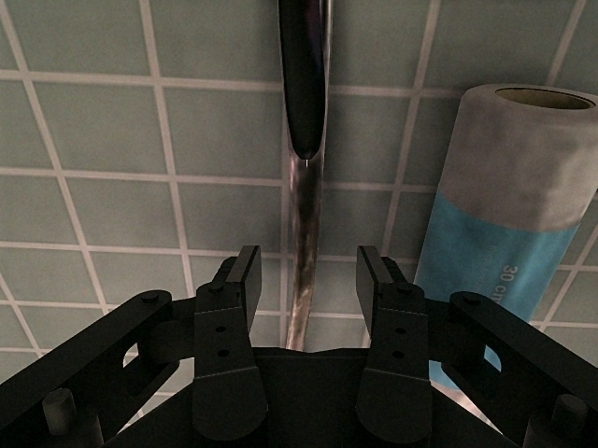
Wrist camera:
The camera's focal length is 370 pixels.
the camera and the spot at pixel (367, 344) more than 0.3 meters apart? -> No.
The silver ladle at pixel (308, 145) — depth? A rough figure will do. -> 12 centimeters.
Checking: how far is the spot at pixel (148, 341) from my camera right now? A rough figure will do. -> 11 centimeters.
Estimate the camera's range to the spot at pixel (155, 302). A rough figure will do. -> 11 centimeters.
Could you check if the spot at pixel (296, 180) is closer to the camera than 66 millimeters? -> No.
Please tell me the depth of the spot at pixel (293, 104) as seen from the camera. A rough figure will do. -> 12 centimeters.
